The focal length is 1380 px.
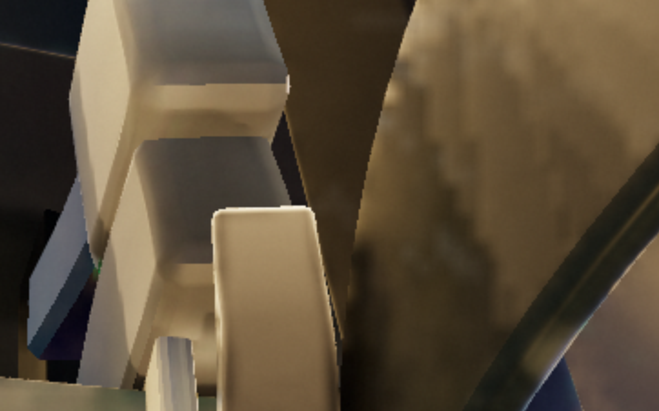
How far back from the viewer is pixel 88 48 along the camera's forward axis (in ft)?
0.846

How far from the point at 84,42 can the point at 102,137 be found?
0.097 ft

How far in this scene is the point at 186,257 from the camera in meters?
0.201

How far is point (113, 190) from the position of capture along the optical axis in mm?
233

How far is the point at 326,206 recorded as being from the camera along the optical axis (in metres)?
0.444

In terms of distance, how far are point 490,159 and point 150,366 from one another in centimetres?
15.4

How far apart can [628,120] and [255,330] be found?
0.032 meters

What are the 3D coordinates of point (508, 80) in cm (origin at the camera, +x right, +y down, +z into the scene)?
(0.9, -0.6, 6.6)

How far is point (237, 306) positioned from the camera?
0.083m

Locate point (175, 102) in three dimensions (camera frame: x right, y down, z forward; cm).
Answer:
(-2.4, -1.6, 21.8)

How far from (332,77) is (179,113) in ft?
0.805

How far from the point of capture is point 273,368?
0.256 ft

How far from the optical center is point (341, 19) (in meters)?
0.464

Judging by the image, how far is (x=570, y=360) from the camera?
0.492 feet

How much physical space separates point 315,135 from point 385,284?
0.390 meters

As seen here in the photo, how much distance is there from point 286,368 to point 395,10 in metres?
0.348

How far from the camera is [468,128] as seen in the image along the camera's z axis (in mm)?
69

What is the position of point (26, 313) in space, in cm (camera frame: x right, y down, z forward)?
(-21.7, 7.8, 97.8)
